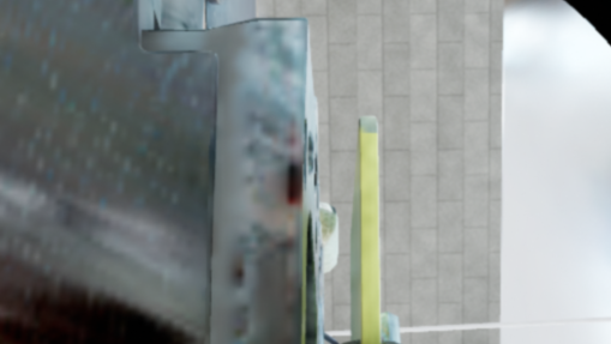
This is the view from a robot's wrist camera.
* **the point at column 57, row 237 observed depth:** 125 mm
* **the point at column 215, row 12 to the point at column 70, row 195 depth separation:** 1479 mm
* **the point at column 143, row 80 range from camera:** 133 mm
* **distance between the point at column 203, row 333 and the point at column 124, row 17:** 62 mm
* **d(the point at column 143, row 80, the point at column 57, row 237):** 32 mm
